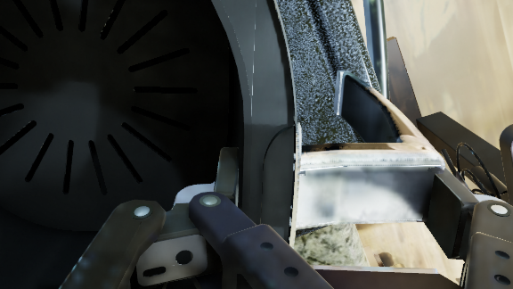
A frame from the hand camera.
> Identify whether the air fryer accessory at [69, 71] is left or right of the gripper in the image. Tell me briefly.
Confirmed: left.
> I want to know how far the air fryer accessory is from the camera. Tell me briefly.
It's 24.3 centimeters away.
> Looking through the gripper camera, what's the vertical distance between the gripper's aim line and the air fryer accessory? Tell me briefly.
Moving 1.8 centimeters up aligns it.
